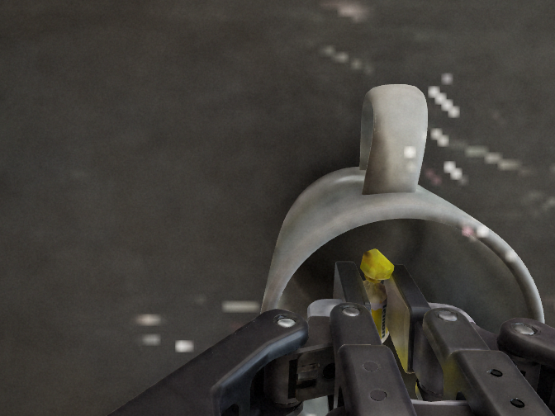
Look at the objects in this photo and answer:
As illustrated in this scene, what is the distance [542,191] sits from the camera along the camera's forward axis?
230 millimetres

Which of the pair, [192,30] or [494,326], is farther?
[192,30]

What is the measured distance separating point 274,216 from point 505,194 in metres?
0.125

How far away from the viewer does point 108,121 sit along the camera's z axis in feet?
0.763

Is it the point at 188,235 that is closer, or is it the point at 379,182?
the point at 379,182

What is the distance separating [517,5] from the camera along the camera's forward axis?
0.671 feet

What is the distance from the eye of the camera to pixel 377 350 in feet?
0.316

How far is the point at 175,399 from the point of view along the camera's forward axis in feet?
0.286

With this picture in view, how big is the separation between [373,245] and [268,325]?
134mm

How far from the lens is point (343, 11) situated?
0.210 m

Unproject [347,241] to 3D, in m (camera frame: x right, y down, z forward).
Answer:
(0.038, 0.018, 0.236)

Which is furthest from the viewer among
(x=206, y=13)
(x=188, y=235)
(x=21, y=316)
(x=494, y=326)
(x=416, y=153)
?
(x=21, y=316)

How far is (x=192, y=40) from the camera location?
0.218m

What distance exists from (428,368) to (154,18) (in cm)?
19.6

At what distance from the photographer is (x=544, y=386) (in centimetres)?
11.9

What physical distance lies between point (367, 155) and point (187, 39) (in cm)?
10.8

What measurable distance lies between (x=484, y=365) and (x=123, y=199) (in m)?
0.203

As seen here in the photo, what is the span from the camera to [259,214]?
0.796 feet

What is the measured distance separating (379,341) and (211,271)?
0.527 feet

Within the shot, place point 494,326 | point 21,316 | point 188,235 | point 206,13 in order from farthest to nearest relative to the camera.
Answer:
point 21,316
point 188,235
point 206,13
point 494,326

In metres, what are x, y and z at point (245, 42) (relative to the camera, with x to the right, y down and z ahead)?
(-0.016, -0.083, 0.217)

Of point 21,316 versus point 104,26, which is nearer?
point 104,26

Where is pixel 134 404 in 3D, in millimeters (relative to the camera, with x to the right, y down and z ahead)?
(-27, 38, 86)
